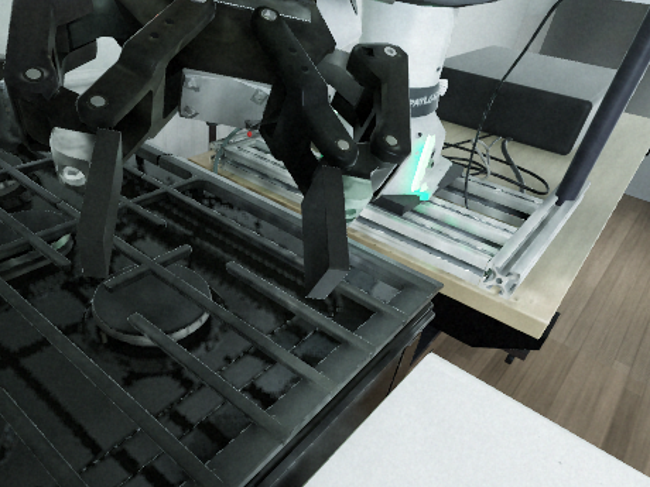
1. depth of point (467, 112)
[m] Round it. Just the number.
1.13
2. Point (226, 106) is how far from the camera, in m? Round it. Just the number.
0.17
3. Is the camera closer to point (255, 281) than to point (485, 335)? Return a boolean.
True
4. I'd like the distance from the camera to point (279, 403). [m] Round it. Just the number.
0.29
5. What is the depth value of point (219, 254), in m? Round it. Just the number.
0.49
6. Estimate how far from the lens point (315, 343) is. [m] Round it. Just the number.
0.38
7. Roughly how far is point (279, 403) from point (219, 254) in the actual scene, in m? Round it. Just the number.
0.24
